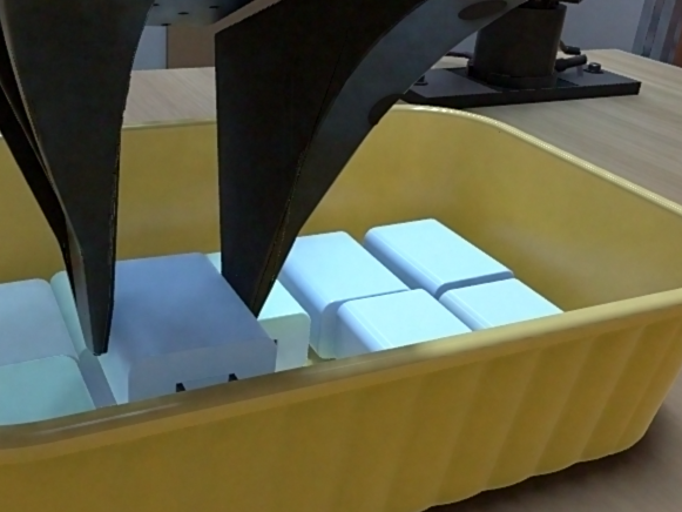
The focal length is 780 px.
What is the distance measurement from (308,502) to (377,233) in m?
0.14

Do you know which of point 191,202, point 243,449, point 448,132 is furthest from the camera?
point 448,132

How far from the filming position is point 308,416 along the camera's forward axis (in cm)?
16.2

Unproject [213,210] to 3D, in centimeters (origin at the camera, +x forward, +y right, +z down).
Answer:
(30.0, -5.0, -1.7)

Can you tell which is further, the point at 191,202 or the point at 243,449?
the point at 191,202

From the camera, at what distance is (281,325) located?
24.8 cm

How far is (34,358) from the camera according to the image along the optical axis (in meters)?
0.21

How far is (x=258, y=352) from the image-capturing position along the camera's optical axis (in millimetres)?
182

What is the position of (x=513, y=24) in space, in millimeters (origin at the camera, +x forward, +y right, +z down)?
(588, 126, -170)

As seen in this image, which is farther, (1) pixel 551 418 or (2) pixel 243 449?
(1) pixel 551 418

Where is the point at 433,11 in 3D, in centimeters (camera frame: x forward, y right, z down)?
(13.0, 1.5, -4.0)

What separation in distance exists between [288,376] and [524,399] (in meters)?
0.07

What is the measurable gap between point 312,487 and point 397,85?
3.56 inches

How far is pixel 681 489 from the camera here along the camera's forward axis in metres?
0.23

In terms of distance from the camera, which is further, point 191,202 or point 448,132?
point 448,132

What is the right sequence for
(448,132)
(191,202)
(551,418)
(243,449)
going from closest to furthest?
(243,449)
(551,418)
(191,202)
(448,132)

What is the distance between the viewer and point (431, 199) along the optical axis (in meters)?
0.34

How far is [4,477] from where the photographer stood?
0.441ft

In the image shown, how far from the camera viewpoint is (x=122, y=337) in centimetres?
17.6

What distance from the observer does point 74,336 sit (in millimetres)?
227

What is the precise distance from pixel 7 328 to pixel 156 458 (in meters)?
0.10

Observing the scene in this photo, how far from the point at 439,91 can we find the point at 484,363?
0.42 metres

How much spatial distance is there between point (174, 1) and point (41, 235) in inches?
5.20
